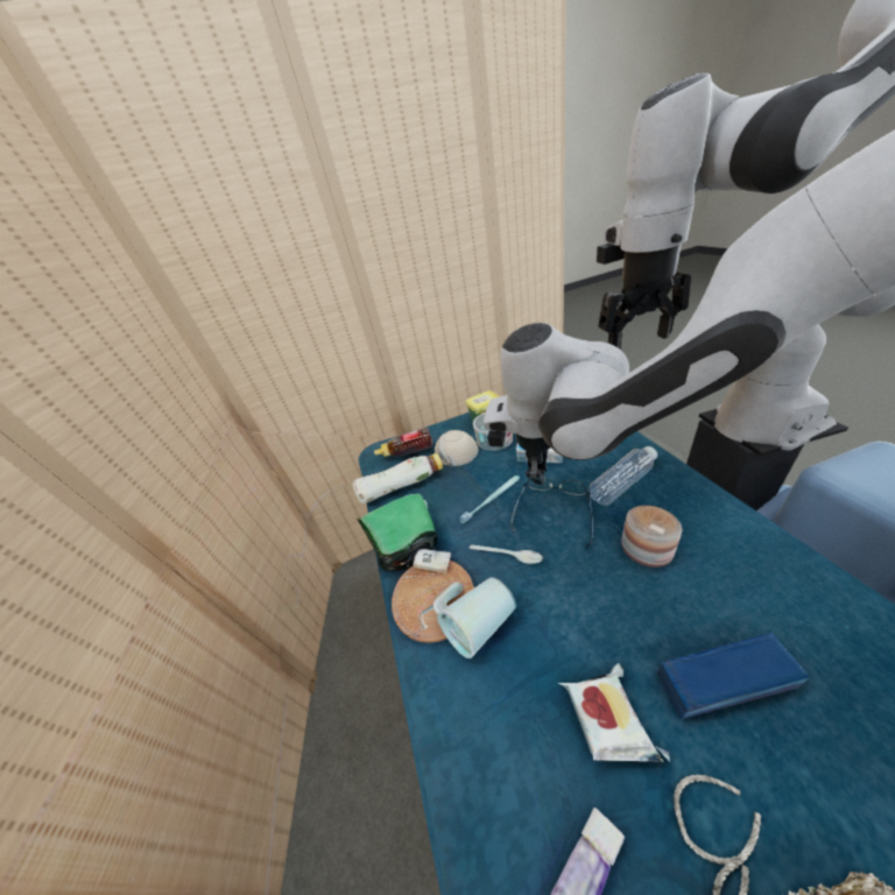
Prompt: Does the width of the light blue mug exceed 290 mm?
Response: No

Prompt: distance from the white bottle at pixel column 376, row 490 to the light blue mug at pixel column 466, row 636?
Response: Approximately 421 mm

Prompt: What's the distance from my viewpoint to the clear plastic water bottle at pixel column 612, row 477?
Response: Approximately 712 mm

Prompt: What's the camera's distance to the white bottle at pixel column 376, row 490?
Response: Approximately 836 mm

